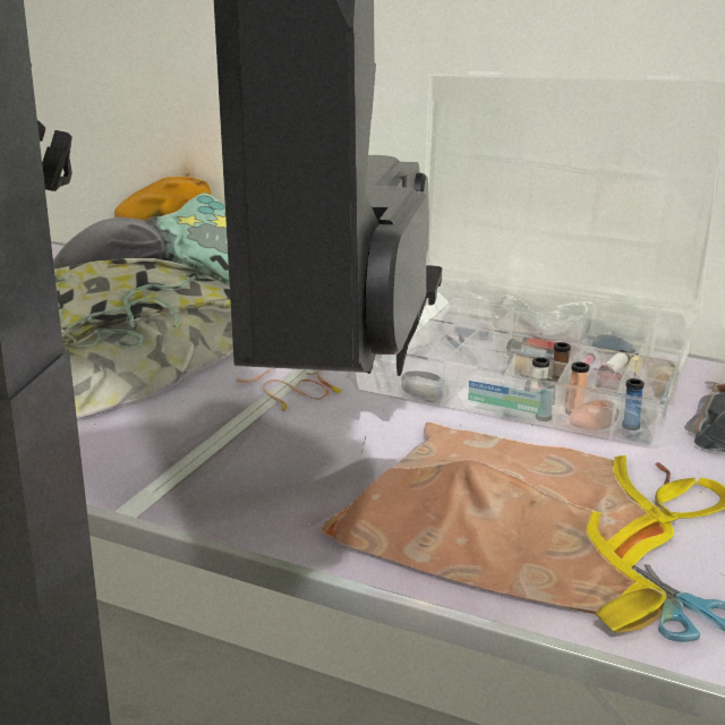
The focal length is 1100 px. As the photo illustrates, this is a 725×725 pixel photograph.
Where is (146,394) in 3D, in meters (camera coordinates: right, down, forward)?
(-0.234, 0.035, 1.190)

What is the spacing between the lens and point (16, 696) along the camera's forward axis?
2.408ft

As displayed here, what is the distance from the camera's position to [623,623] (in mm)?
827

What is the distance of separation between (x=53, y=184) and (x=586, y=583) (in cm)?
71.8

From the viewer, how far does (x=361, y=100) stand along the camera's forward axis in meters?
0.634

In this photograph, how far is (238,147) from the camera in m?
0.636

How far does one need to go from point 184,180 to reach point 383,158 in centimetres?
69.4

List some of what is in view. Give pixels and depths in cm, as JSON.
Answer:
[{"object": "peach printed cloth", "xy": [501, 534], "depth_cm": 93.8}, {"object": "blue handled scissors", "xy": [673, 604], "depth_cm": 85.7}]

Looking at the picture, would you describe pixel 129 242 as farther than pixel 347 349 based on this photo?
Yes

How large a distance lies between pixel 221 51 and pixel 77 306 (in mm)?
696

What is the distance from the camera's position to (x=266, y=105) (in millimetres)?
619

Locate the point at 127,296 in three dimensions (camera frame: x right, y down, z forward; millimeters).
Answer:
(-274, -77, 1280)

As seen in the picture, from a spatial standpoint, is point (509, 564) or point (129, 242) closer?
point (509, 564)

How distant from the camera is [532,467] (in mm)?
1049

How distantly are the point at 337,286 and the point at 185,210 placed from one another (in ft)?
3.002

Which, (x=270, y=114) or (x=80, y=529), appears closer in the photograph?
(x=270, y=114)

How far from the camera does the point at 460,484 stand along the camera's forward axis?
0.962 meters

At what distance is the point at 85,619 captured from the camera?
0.768 m
